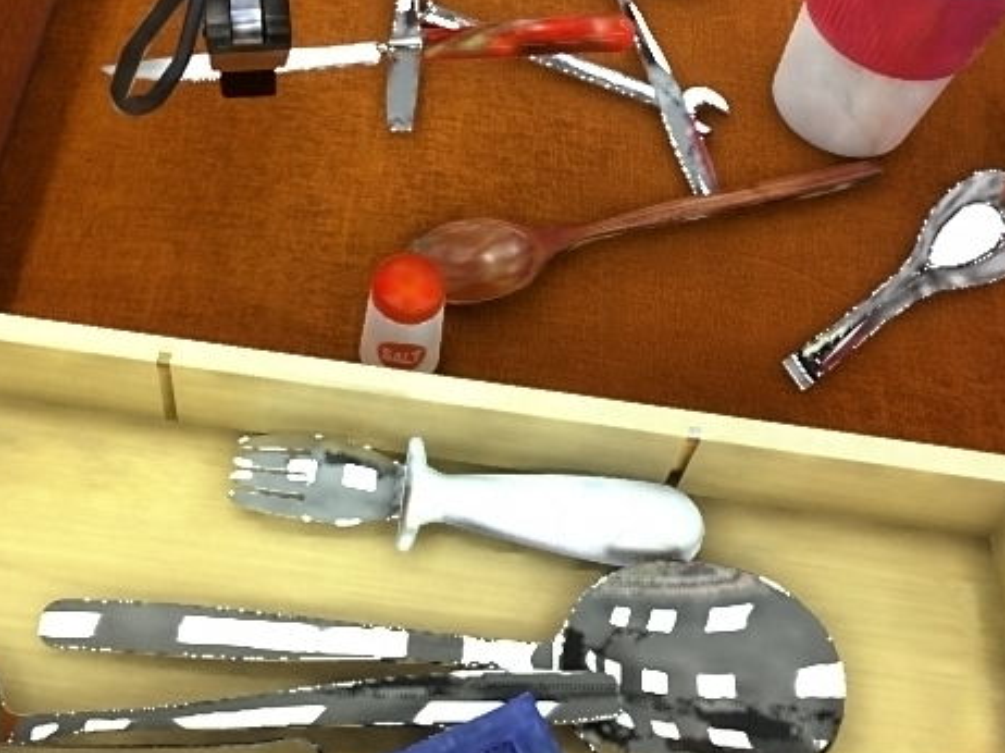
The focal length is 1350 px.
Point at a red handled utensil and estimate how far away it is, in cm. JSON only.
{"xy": [573, 29], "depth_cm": 53.6}
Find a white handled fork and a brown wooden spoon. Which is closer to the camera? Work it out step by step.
White handled fork: at (612, 514), depth ≈ 38.1 cm
Brown wooden spoon: at (479, 253), depth ≈ 58.6 cm
Depths: 38.1 < 58.6
Closer: white handled fork
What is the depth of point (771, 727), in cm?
35.4
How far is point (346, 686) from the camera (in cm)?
34.3
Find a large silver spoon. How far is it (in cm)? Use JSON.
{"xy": [695, 664], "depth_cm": 36.8}
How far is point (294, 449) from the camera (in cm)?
38.9
